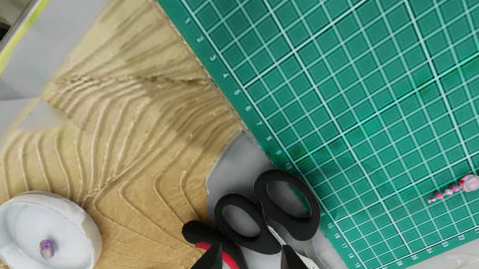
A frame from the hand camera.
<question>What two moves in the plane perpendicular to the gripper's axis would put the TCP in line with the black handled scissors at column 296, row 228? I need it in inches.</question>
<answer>right 1.1 in, then down 0.9 in</answer>
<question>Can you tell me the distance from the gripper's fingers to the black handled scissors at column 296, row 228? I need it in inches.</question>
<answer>approx. 2.4 in</answer>
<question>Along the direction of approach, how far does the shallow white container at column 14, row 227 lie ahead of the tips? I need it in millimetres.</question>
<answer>approx. 56 mm</answer>
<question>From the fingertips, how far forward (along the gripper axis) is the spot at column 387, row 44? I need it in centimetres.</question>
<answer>approx. 5.5 cm</answer>
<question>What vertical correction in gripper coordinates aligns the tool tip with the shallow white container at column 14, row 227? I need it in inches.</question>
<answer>down 1.4 in</answer>
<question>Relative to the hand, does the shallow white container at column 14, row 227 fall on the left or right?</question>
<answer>left</answer>
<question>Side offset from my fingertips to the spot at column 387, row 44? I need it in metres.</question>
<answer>right 0.061 m</answer>
